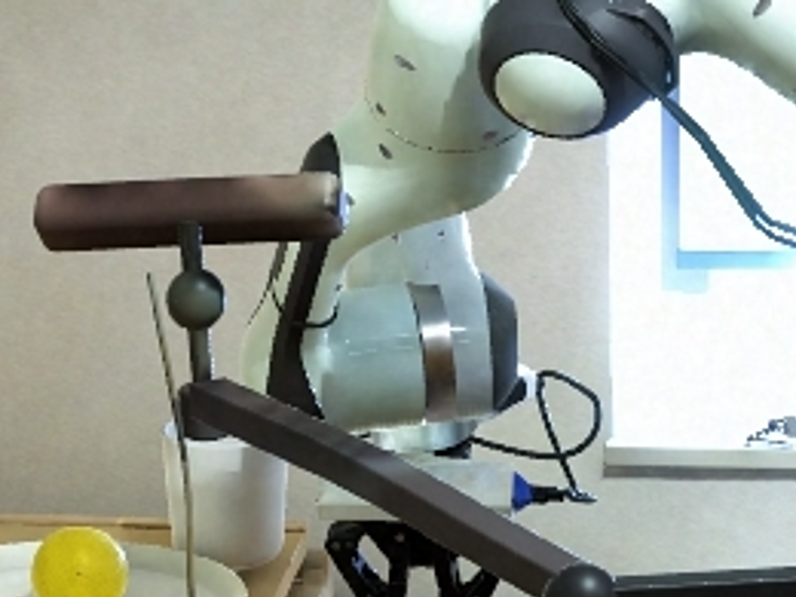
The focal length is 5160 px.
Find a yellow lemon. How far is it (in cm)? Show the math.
Position in the image: (93, 580)
Edges: (31, 574), (128, 574)
Size in the image = 128 - 31 = 97 px
Actual size ~ 6.8 cm
Distance from the camera = focal length * actual size / size in the image = 5160 * 6.8 / 97 = 361.7 cm
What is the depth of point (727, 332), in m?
4.254
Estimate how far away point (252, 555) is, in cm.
376.7
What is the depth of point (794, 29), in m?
3.037
